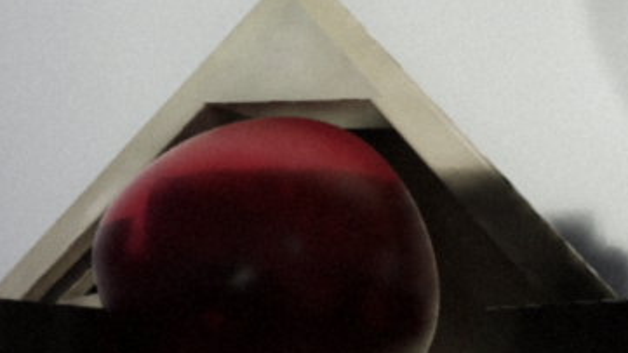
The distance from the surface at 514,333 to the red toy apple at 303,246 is 40 mm.
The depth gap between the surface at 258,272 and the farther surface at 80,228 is 50 mm.
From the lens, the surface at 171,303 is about 90 mm away.
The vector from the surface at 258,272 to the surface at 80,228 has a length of 73 mm.
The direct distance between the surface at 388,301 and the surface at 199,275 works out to 35 mm.
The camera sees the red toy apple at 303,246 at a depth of 93 mm.
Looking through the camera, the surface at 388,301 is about 99 mm away.
